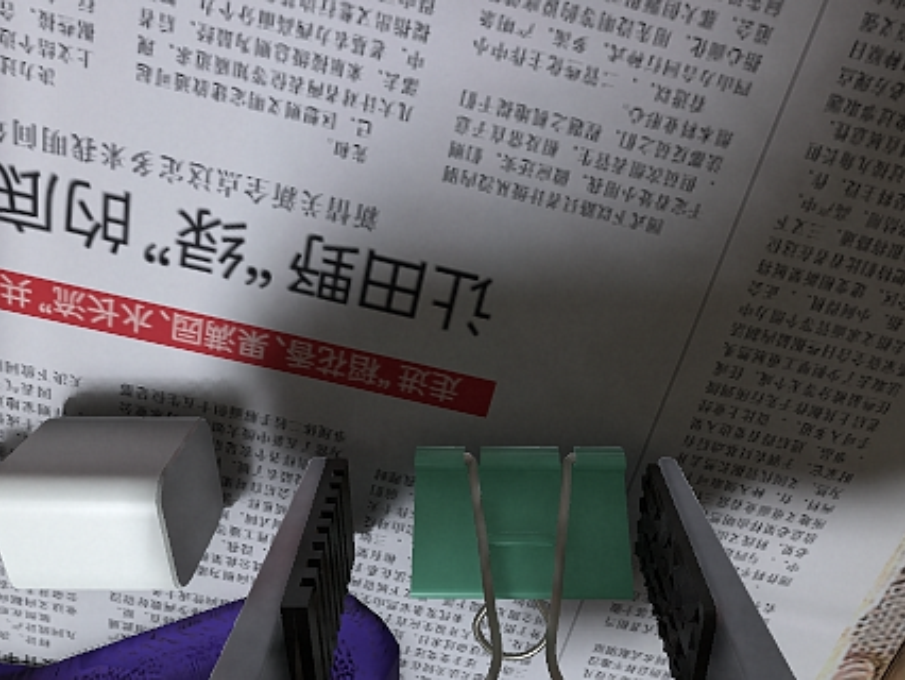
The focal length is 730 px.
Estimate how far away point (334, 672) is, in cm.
16.1
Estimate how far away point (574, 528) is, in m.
0.138
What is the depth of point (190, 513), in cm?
13.4
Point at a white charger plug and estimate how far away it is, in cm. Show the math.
Position in the image: (52, 528)
Endpoints: (75, 416), (75, 588)
Apparent size = 588 - 416 = 172 px
Actual size ≈ 3.1 cm
Depth = focal length × actual size / apparent size = 730 × 3.1 / 172 = 13.2 cm
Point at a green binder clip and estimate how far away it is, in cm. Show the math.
Position in the image: (559, 551)
Endpoints: (412, 563), (630, 563)
Apparent size = 630 - 412 = 218 px
Actual size ≈ 4.0 cm
Depth = focal length × actual size / apparent size = 730 × 4.0 / 218 = 13.4 cm
